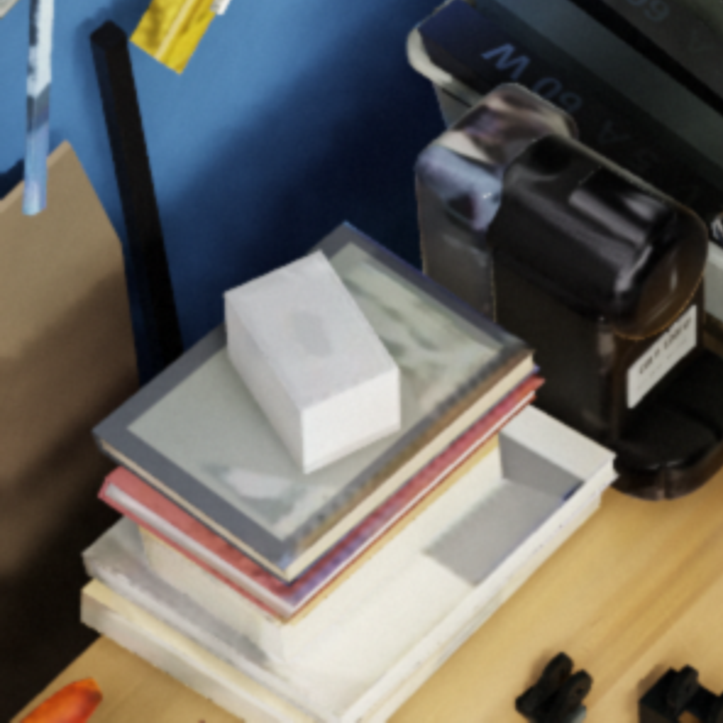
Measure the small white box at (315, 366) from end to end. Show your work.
Physical size ≈ 12.8 cm
Endpoints: (258, 278), (366, 444)
Size in pixels = √((366 - 258)² + (444 - 278)²) = 198 px
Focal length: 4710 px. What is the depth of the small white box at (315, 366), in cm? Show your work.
Depth = focal length · physical size / size in pixels = 4710 · 12.8 / 198 = 304.5 cm
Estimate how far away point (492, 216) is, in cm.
313.1
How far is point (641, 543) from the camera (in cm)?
320.6
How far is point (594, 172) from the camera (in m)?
3.119
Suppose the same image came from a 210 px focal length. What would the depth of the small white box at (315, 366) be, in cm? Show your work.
Depth = focal length · physical size / size in pixels = 210 · 12.8 / 198 = 13.6 cm
